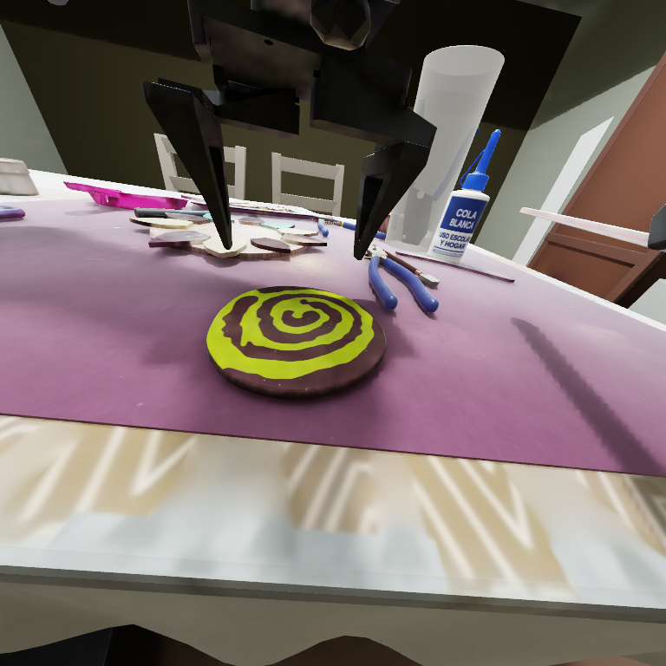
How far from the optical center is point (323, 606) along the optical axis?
69 millimetres

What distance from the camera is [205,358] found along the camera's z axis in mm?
112

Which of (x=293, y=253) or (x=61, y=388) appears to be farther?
(x=293, y=253)

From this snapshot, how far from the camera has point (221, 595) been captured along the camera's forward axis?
2.51 inches

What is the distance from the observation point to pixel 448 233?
0.346 meters

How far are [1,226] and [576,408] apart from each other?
0.526 m

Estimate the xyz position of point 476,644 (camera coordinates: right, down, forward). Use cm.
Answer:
(8.1, 17.5, 12.1)

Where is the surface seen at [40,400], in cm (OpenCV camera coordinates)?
(-11.3, 2.6, 8.3)

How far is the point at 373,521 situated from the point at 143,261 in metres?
0.269

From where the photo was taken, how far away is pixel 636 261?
3.074ft

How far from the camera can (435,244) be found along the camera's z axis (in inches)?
14.42

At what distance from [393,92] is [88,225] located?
0.385 meters

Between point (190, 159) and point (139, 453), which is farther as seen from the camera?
point (190, 159)

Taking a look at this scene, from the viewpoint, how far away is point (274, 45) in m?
0.096

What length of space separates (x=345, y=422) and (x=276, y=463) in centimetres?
3.1

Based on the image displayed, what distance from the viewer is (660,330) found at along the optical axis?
0.236 m

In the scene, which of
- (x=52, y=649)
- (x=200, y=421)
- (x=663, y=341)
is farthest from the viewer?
(x=52, y=649)

